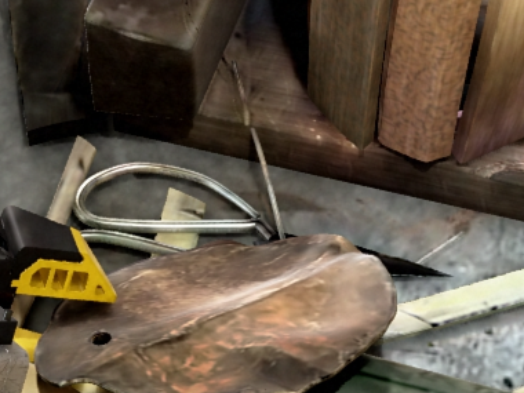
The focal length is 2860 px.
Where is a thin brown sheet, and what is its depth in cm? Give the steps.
Pixel: (166, 306)
Edge pixels: (34, 348), (396, 301)
Size in the image = sqrt((396 - 34)^2 + (348 - 301)^2) = 365 px
Physical size: about 18.5 cm
Depth = focal length * physical size / size in the image = 2860 * 18.5 / 365 = 145.0 cm
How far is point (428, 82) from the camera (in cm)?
149.4
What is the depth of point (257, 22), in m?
1.62
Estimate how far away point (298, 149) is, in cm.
157.4
